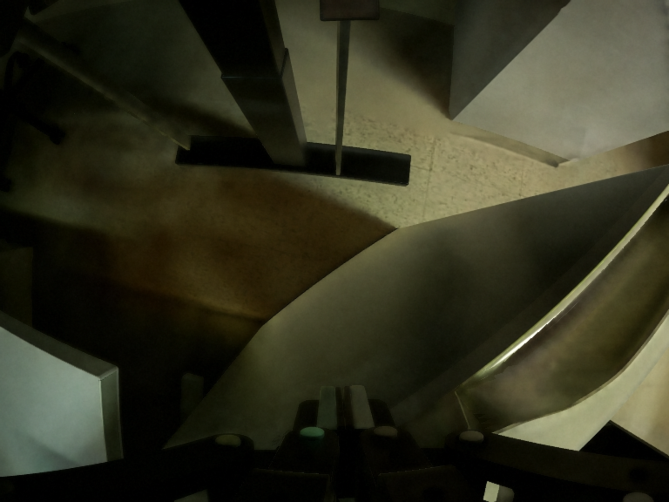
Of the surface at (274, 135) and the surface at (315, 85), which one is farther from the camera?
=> surface at (315, 85)
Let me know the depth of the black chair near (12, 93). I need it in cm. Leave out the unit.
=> 74
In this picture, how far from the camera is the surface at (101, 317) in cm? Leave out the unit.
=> 90
